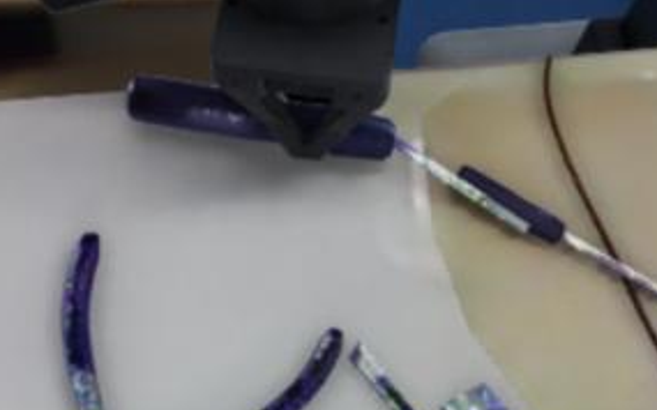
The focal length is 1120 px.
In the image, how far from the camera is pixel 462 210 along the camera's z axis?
1.715 ft

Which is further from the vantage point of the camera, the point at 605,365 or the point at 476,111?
the point at 476,111

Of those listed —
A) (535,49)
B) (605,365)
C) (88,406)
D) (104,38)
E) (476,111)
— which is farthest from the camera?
(535,49)

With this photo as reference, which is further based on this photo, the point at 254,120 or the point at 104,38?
the point at 104,38

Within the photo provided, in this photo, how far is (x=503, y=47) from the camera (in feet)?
4.12

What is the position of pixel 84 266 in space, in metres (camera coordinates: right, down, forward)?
(-0.103, 0.026, 0.477)

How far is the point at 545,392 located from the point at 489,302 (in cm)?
4.7

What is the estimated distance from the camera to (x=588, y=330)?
0.50 m

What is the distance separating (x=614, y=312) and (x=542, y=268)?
0.04 metres

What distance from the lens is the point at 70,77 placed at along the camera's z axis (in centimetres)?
91.7

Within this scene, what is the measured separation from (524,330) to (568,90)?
0.13 m

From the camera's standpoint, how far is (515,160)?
0.54 metres

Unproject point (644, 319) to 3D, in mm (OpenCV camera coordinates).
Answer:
(143, 52, 505)

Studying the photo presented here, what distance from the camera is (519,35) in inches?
49.92

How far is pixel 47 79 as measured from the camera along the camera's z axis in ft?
3.00

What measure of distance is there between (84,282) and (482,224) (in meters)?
0.18

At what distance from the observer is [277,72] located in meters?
0.41
